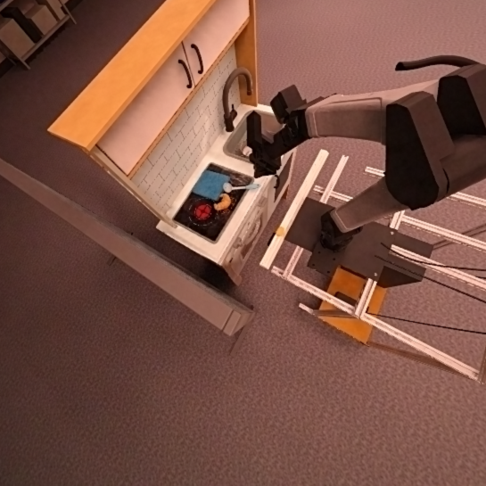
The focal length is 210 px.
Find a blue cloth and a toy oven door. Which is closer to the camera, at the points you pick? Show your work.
Blue cloth: pixel (211, 185), depth ≈ 75.5 cm
Toy oven door: pixel (257, 225), depth ≈ 83.2 cm
Compare the depths: 75.5 < 83.2
Answer: blue cloth
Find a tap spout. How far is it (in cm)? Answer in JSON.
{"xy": [226, 100], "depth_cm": 72.6}
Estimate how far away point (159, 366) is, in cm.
117.5
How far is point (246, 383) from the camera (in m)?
1.059
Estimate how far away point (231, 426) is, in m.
1.009
